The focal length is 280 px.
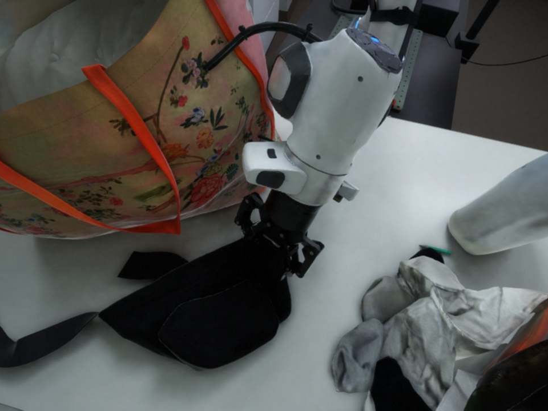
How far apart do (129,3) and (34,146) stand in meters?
0.284

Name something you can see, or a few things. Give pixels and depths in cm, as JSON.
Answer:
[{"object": "black bag", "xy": [252, 306], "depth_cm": 42.6}, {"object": "white crumpled cloth", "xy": [472, 333], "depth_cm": 34.6}, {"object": "crumpled garment", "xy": [428, 343], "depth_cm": 38.6}, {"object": "grey sock", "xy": [366, 338], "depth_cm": 42.6}]

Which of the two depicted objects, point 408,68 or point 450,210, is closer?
point 450,210

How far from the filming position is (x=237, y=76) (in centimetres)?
36.7

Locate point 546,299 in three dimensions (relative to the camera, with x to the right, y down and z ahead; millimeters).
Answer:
(349, 121, 342)

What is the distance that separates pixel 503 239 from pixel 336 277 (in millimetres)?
282

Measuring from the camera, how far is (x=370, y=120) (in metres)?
0.277

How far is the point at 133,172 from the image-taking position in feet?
1.239

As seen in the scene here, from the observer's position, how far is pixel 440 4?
954 millimetres

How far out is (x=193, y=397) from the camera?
16.29 inches

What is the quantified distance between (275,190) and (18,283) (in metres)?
0.480

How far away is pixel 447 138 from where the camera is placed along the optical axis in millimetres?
685

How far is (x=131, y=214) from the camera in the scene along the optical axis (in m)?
0.436

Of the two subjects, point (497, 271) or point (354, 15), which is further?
point (354, 15)

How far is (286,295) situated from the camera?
1.540 feet

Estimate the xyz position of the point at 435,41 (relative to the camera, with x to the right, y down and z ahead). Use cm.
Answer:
(59.8, -60.6, 100.1)

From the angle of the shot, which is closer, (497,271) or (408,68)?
(497,271)

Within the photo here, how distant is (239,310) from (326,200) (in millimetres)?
215
